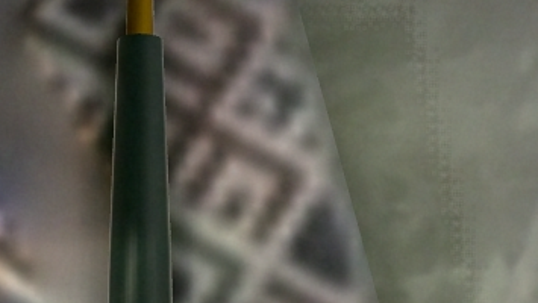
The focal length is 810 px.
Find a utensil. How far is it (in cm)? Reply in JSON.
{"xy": [141, 270], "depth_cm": 15.3}
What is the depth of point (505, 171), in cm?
16.5
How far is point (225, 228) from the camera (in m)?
0.163
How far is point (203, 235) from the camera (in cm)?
16.3
